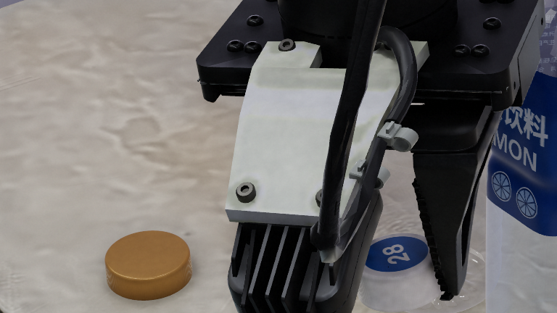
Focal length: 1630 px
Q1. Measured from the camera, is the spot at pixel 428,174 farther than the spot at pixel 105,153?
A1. No.

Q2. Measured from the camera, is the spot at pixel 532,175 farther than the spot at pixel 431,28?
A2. Yes.

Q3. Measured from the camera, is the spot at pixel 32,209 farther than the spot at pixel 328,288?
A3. Yes.

